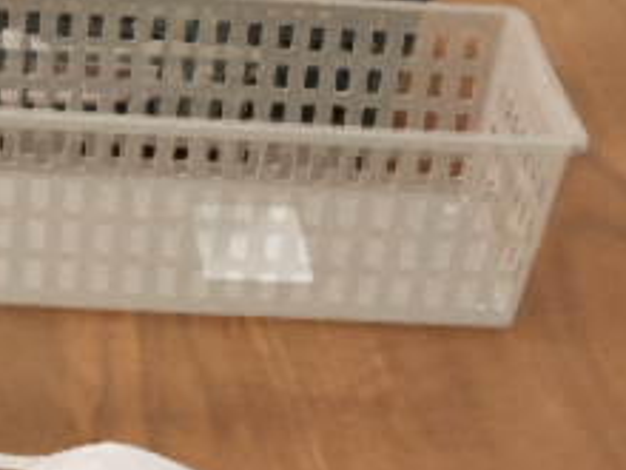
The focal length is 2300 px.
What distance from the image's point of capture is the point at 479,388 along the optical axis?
90.3 cm

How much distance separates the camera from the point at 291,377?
89.3 centimetres

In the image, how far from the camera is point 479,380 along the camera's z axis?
90.8 cm

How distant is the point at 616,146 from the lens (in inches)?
43.00

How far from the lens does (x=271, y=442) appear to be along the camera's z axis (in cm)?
85.5

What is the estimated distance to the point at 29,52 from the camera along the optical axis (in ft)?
3.26

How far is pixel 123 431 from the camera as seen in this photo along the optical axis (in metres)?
0.85
